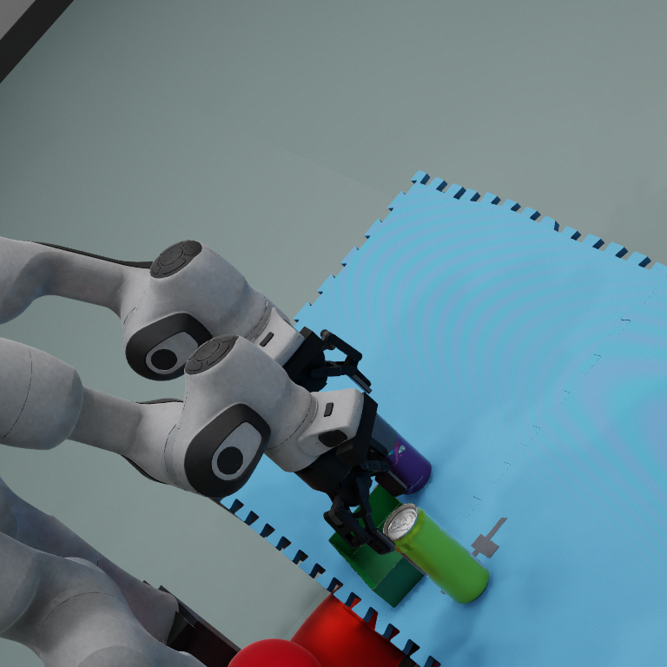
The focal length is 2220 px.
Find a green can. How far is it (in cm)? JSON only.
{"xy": [443, 550], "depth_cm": 268.5}
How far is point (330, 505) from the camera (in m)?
3.084
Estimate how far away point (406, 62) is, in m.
4.682
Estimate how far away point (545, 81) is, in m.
4.257
